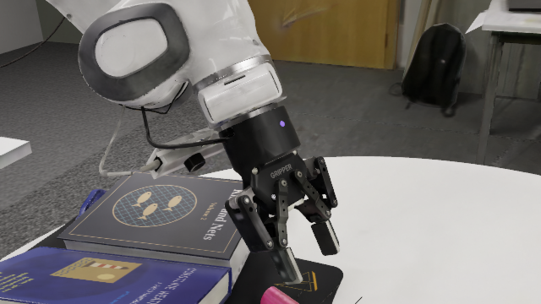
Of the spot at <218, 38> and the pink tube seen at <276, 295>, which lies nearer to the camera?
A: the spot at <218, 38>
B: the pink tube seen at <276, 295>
A
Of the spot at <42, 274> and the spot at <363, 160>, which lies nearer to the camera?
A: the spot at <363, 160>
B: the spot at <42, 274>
B
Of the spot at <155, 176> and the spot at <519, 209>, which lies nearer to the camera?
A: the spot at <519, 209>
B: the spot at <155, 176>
B
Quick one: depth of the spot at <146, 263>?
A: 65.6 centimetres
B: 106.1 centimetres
A
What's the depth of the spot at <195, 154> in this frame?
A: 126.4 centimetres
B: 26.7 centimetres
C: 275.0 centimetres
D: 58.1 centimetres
D
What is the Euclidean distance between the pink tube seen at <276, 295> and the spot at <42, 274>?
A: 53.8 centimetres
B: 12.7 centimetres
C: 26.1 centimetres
C
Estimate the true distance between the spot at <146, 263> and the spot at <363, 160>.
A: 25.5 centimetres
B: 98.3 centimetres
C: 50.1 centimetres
C
